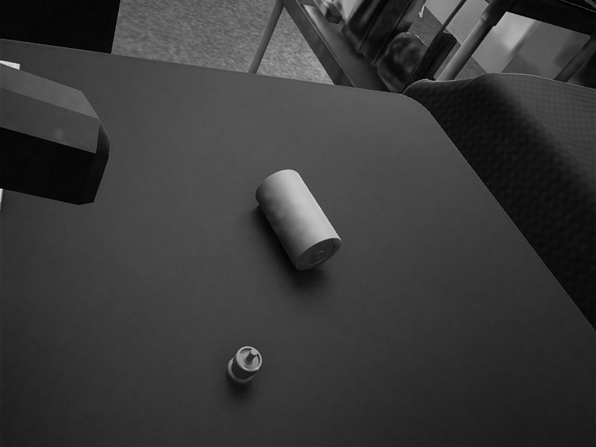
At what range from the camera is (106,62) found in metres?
0.372

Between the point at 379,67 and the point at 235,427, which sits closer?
the point at 235,427

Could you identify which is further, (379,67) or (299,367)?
(379,67)

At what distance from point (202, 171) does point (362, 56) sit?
1.213m

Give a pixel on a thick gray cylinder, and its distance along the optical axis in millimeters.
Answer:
(290, 223), 304 millimeters

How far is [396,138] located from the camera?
47.7 cm

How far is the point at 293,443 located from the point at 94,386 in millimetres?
97

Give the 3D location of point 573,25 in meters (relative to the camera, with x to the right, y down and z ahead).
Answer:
(0.567, -0.407, 1.032)

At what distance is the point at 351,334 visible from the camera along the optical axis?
0.986 feet

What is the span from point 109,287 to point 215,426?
88mm

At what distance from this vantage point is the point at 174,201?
0.311 m

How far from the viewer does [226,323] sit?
0.887ft

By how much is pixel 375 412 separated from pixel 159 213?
0.551 feet

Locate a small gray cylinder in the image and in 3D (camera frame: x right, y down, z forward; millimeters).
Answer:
(248, 366), at (-24, 70, 244)

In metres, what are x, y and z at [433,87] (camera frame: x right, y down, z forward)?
(0.213, -0.215, 0.789)

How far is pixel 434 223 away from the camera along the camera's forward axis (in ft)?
1.350

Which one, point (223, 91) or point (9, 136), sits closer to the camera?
point (9, 136)

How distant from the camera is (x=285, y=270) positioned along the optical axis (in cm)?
31.2

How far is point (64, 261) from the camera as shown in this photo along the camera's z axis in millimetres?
255
